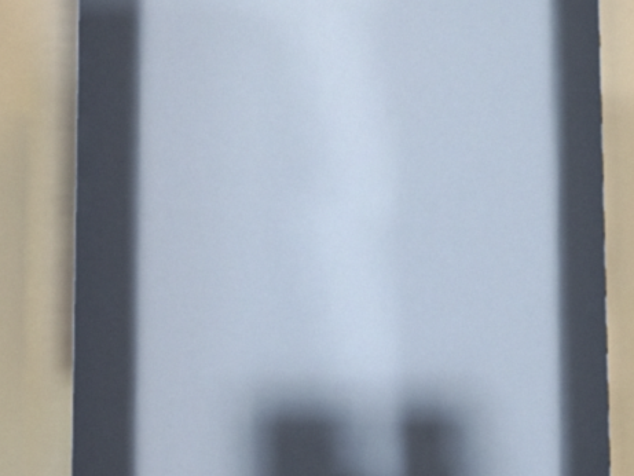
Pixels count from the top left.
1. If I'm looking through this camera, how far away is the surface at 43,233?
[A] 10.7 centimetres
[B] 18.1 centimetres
A
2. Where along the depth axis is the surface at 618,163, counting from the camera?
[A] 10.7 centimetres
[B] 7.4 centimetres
A
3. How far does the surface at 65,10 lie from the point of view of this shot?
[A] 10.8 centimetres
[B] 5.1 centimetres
A
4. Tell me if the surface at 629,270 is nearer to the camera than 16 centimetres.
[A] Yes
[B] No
A
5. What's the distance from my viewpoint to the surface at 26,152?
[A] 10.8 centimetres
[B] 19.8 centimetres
A
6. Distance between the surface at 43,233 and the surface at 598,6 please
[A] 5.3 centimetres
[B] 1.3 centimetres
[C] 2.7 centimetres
A
